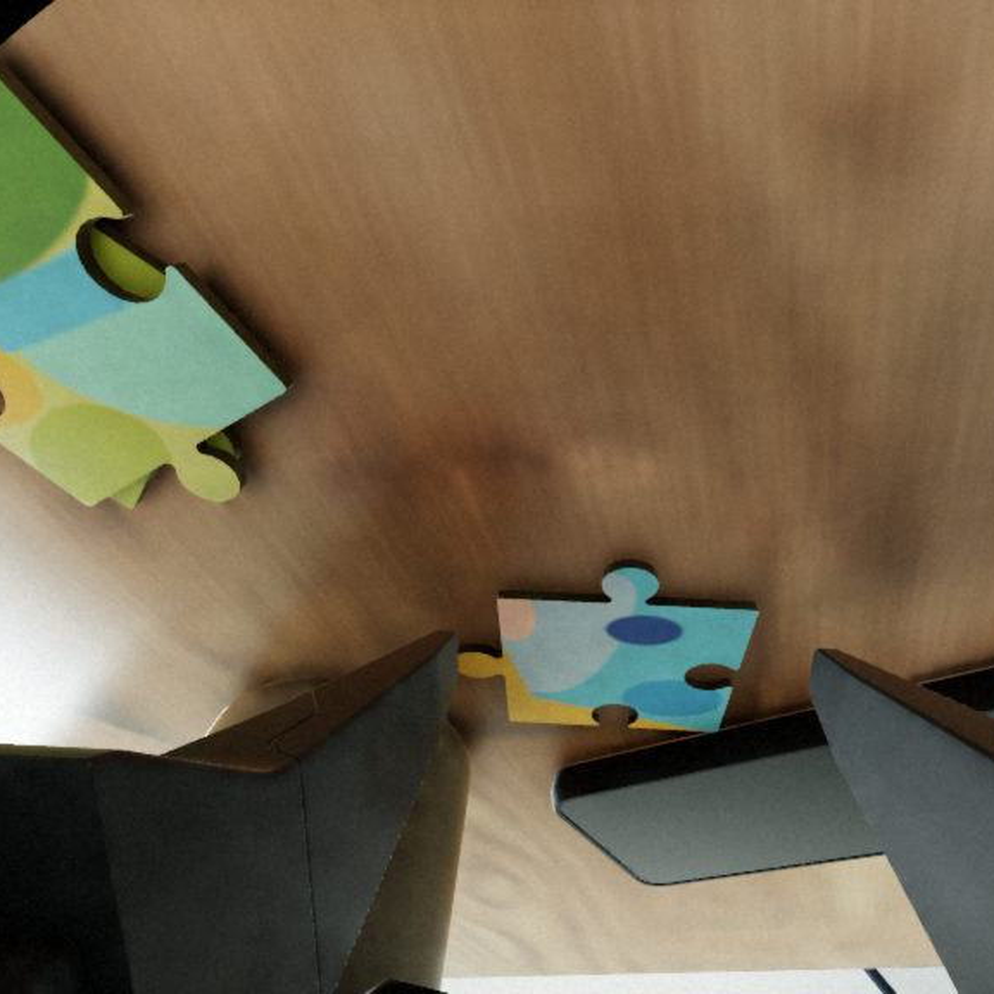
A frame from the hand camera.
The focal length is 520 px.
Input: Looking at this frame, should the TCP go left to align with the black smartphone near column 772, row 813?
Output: no
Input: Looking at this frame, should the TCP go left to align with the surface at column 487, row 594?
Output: yes
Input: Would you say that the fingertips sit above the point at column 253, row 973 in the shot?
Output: yes
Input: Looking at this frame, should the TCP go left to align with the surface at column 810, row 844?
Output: no
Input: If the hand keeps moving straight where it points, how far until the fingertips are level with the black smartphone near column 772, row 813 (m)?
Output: 0.035 m
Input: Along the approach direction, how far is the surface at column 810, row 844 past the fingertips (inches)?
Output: 1.7 in
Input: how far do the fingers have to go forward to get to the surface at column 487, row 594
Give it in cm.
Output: 1.2 cm
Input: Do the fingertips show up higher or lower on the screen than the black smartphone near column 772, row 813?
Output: higher
